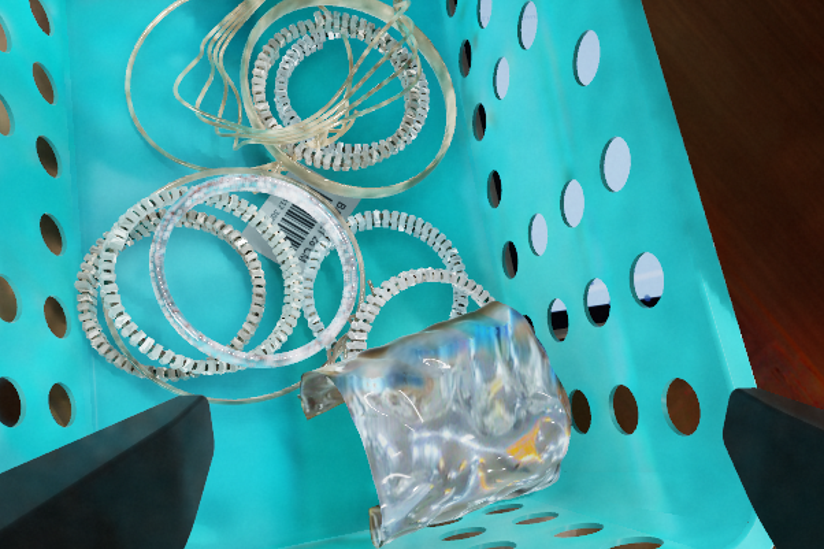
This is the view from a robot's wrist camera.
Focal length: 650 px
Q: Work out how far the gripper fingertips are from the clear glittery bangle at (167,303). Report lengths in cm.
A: The distance separating the clear glittery bangle at (167,303) from the fingertips is 13.9 centimeters.
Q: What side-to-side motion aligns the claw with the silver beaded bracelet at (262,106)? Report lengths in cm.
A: To line the gripper up with the silver beaded bracelet at (262,106), it needs to move 6.6 centimeters left.
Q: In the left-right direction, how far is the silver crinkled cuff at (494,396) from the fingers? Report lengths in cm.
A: The lateral move that lines the hand up with the silver crinkled cuff at (494,396) is 1.3 centimeters right.
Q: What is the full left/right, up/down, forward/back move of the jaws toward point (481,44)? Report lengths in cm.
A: To touch point (481,44), the robot must shift its gripper 1.8 centimeters right, 6.5 centimeters up and 19.1 centimeters forward.
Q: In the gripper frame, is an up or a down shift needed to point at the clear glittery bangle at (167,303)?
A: In the gripper's own frame, the vertical direction toward the clear glittery bangle at (167,303) is down.
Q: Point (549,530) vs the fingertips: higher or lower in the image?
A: In the image, point (549,530) appears lower than the fingertips.
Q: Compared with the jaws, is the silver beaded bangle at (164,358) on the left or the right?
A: Relative to the gripper, the silver beaded bangle at (164,358) is on the left.
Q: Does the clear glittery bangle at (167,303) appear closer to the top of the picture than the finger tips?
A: Yes.
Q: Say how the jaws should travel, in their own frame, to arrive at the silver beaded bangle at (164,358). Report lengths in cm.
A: Using the gripper's own axes, the move from the fingertips to the silver beaded bangle at (164,358) is 9.3 centimeters left, 3.1 centimeters down and 10.6 centimeters forward.
